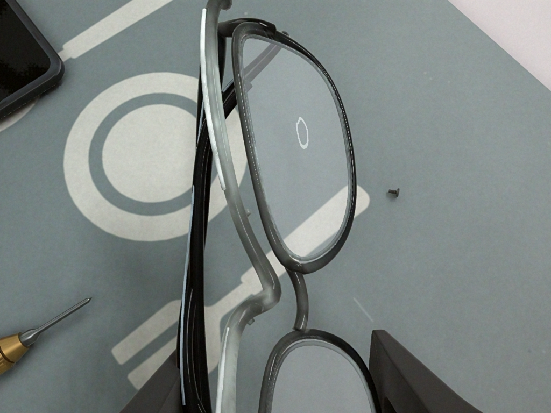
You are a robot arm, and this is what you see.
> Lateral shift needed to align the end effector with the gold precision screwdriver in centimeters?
8.9 centimetres to the left
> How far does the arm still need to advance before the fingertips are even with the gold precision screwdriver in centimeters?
around 3.4 centimetres
